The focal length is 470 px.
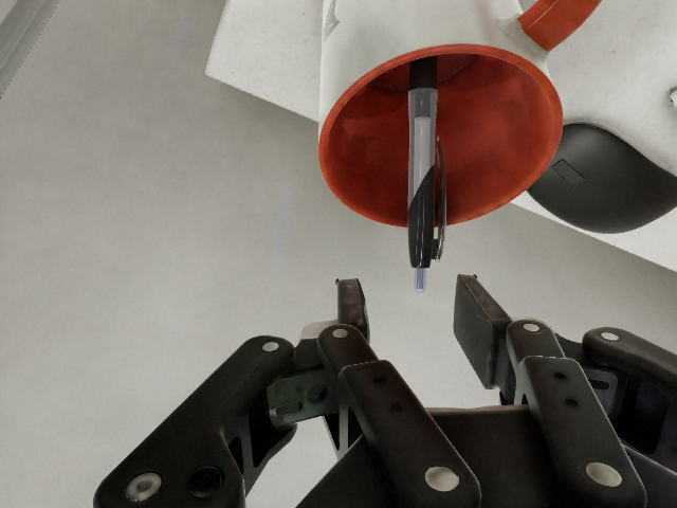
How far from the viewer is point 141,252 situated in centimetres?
25.6

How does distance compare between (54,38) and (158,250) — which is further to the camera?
(54,38)

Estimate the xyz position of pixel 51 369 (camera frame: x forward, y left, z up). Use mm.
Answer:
(208, 128, -52)

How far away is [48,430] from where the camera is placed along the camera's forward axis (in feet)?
0.643

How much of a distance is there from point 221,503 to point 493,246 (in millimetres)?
378

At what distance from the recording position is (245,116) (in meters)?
0.350

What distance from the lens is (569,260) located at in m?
0.463

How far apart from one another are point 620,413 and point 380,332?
0.185m

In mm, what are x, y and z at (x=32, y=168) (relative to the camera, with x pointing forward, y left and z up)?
(251, 165, 46)

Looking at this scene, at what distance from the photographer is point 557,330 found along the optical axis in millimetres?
396

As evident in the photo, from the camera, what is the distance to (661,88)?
9.96 inches

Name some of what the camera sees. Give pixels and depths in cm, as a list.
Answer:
- pen [421,240]: 18.5 cm

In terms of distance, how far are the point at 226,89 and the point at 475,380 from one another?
281 millimetres

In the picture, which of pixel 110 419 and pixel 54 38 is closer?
pixel 110 419

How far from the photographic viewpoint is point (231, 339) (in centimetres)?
25.5

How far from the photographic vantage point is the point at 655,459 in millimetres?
110

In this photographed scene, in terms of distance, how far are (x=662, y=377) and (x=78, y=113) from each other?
31.2 cm

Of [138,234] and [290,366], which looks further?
[138,234]
